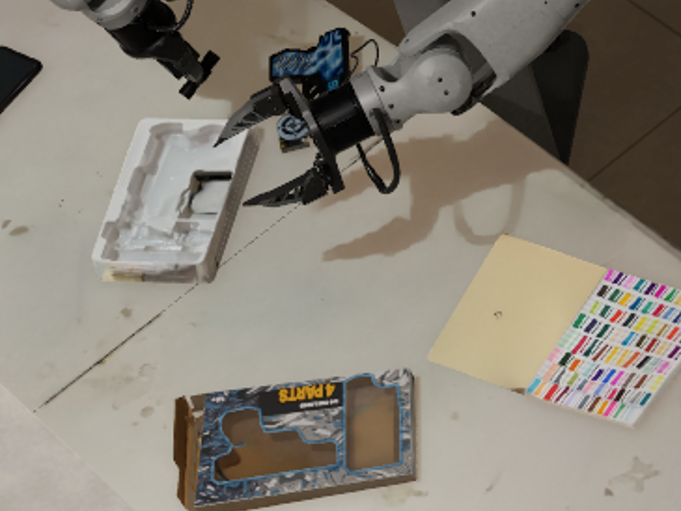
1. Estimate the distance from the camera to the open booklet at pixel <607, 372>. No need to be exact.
15 ft
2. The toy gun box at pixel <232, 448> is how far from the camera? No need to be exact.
15 ft
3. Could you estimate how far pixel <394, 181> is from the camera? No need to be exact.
15 ft
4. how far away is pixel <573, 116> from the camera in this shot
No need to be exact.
19 ft
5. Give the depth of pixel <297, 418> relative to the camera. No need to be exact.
15 ft
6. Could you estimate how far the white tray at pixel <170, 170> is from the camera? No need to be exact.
16 ft
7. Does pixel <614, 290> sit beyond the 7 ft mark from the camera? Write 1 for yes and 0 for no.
1
